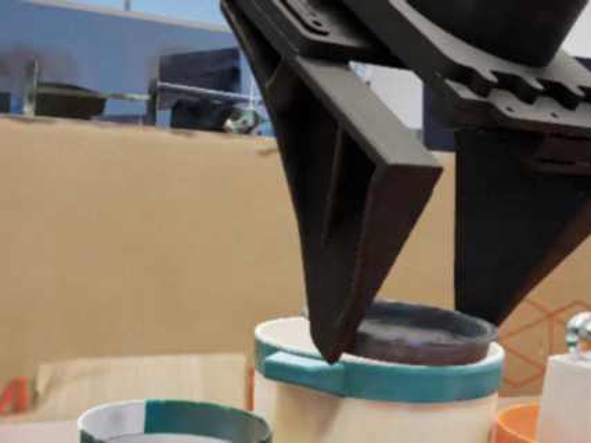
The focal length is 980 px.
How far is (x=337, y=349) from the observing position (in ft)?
0.985

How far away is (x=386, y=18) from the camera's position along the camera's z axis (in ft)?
0.931

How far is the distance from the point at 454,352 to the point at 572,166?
6.7 centimetres

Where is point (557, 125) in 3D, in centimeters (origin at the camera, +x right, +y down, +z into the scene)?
(7.5, -2.7, 27.8)

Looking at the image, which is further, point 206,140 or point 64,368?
point 206,140

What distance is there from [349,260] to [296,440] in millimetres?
179

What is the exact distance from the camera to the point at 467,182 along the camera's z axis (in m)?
0.353

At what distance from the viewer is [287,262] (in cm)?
62.5

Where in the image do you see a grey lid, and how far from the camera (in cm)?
(385, 319), 36.0 cm

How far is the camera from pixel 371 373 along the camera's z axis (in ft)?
1.412

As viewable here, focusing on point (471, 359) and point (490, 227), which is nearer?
point (471, 359)

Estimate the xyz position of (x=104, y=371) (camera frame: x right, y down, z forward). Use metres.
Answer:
(-0.110, 0.087, 0.563)

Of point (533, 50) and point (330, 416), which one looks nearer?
point (533, 50)

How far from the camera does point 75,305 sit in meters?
0.559

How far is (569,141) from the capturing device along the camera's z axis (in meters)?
0.289

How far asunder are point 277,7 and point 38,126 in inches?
11.96

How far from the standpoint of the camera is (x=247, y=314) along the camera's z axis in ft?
1.995

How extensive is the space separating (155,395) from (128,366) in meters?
0.024
